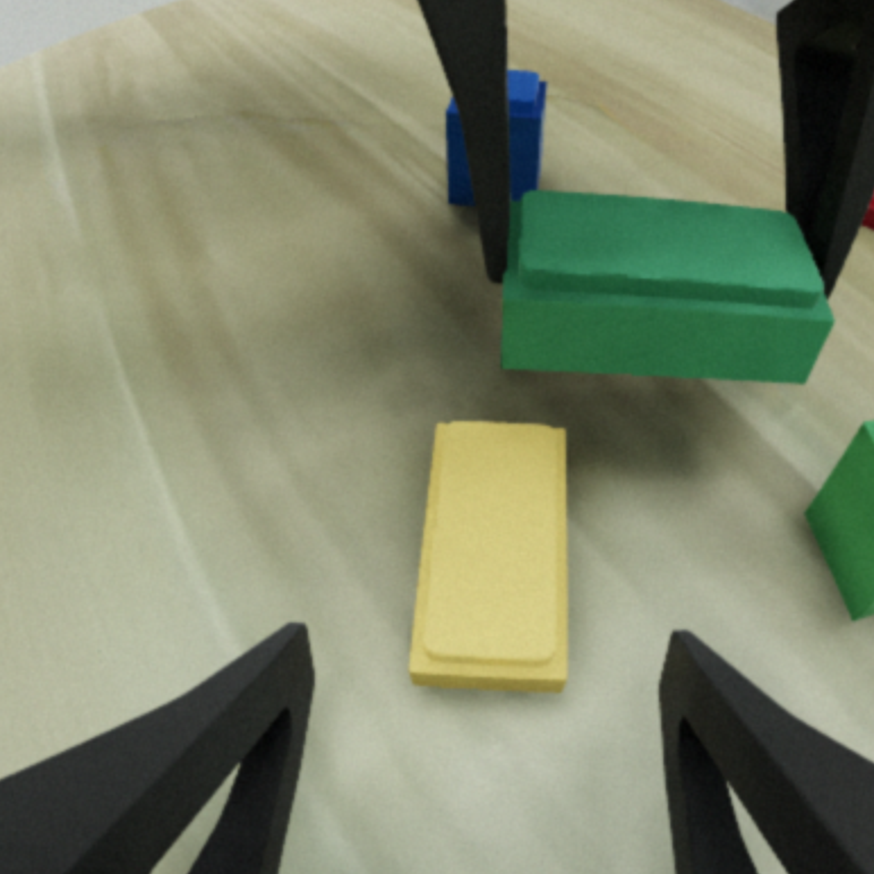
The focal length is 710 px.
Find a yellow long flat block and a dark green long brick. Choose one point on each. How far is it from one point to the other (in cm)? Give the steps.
Yellow long flat block: at (515, 601), depth ≈ 14.0 cm
Dark green long brick: at (614, 293), depth ≈ 12.6 cm
Difference in the image plane ≈ 6.2 cm
Depth difference = 14.0 − 12.6 = 1.4 cm
Straight-line distance = √(difference in the image plane² + depth difference²) = √(6.2² + 1.4²) = 6.4 cm
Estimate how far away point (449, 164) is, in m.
0.235
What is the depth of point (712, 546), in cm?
16.4
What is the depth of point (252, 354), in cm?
20.1
